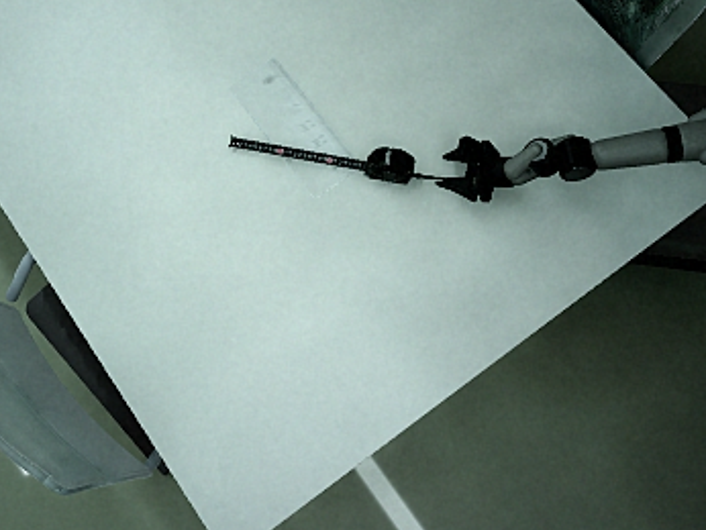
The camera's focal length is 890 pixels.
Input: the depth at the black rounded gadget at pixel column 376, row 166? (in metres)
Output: 1.67 meters
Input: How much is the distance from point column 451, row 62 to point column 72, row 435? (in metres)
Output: 1.04 meters
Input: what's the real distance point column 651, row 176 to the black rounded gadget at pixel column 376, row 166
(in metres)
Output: 0.53 meters
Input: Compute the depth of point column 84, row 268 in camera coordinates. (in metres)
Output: 1.68 meters
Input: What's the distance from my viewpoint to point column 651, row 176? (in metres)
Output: 1.74 meters
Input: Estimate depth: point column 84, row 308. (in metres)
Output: 1.66 meters
